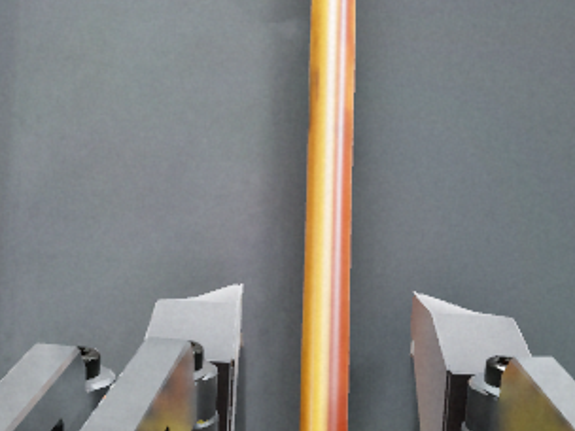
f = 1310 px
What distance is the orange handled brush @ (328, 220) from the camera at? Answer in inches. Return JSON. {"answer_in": 9.5}
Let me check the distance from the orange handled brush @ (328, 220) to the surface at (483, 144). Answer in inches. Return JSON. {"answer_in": 1.6}
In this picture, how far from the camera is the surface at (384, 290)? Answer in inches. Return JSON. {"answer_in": 9.6}
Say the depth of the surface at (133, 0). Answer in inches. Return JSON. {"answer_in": 11.0}
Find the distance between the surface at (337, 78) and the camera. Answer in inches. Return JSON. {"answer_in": 10.2}
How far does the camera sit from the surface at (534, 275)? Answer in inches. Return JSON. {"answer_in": 9.7}
